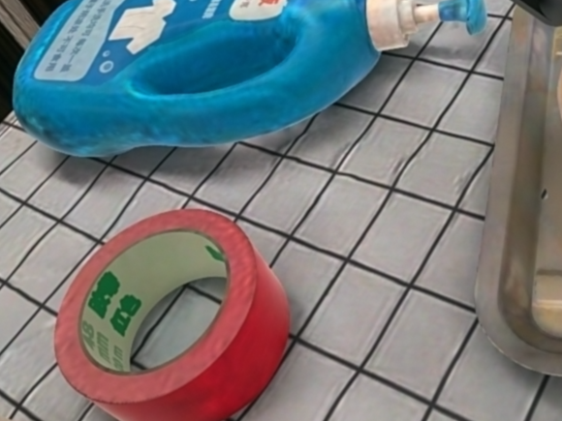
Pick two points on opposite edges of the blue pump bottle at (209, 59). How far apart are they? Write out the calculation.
True size ~ 28.0 cm
Edges: (13, 88), (487, 19)
Size in the image = sqrt((487 - 13)**2 + (88 - 19)**2) = 479 px
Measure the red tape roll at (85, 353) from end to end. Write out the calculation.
True size ~ 9.5 cm
Edges: (79, 393), (264, 261)
Size in the image = sqrt((264 - 79)**2 + (393 - 261)**2) = 227 px
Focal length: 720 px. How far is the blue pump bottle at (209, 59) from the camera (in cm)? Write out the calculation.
Distance from the camera = focal length * true size / size in the image = 720 * 28.0 / 479 = 42.1 cm
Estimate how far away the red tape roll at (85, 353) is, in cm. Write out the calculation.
Distance from the camera = focal length * true size / size in the image = 720 * 9.5 / 227 = 30.1 cm
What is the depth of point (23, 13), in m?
1.089
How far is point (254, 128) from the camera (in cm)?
40.0
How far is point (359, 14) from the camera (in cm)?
40.8
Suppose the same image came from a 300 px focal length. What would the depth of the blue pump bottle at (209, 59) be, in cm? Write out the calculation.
Distance from the camera = focal length * true size / size in the image = 300 * 28.0 / 479 = 17.5 cm
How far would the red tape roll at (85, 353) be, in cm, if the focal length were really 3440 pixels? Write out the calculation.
Distance from the camera = focal length * true size / size in the image = 3440 * 9.5 / 227 = 144.0 cm
